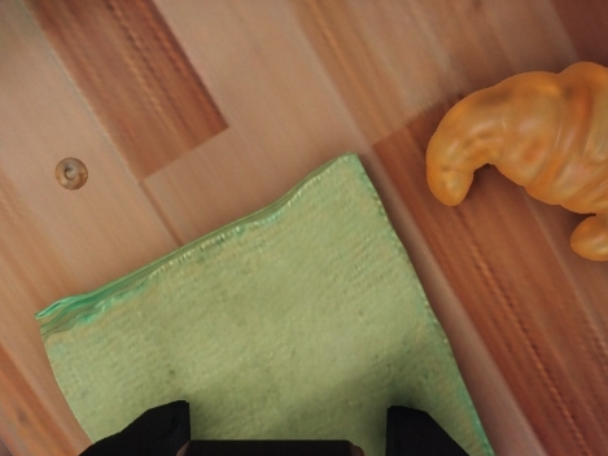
Query: What's the range from the camera to the spot at pixel column 75, row 279 in meters? Digits only.
Result: 0.158
Query: Calculate the distance from the spot at pixel column 75, row 279 to the spot at pixel column 22, row 60. Give it in meters. Digits only.
Result: 0.060
Query: Tell me how far into the scene the spot at pixel column 405, row 294 sits, measured from the camera. Give it in meters. Digits only.
Result: 0.150
Query: If I drew a straight line from the spot at pixel column 157, row 194 to the spot at pixel column 405, row 294, how long would it be in meters? Digits only.
Result: 0.073
Query: The spot at pixel column 22, row 60 — depth in meters? Digits only.
Result: 0.149
Query: How far away does the spot at pixel column 157, row 194 sit from the point where this was shot in meters? Digits only.
Result: 0.154
Query: What's the camera's distance to the spot at pixel column 105, row 303 in meters? Digits only.
Result: 0.151
